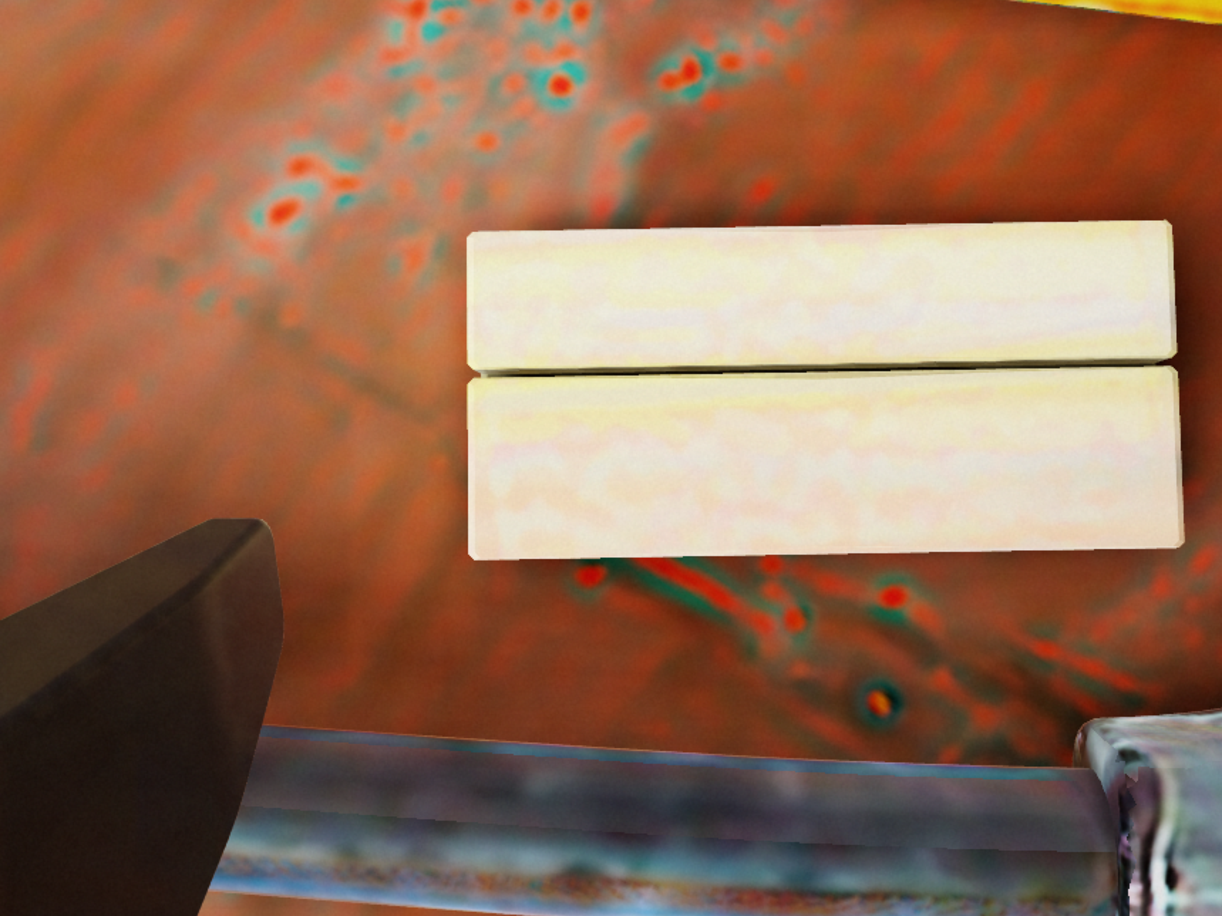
1. Is the small pale wood block at 655,381's width bigger than 0.066 m?
no
2. I'm curious how long the small pale wood block at 655,381 is. Use metres. Round it.
0.07
